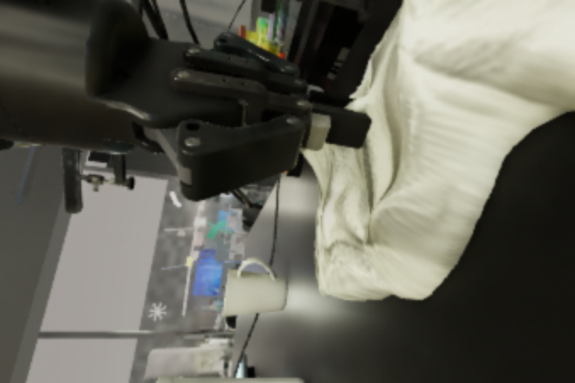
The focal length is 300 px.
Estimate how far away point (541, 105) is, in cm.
10.6
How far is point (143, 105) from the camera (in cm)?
12.6
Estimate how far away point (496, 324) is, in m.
0.12
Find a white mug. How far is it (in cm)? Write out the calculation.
Position in the image: (241, 287)
Edge pixels: (226, 287), (287, 287)
Size in pixels = 287 - 226 = 61 px
Real size ~ 10.9 cm
Depth = focal length * real size / size in pixels = 300 * 10.9 / 61 = 53.6 cm
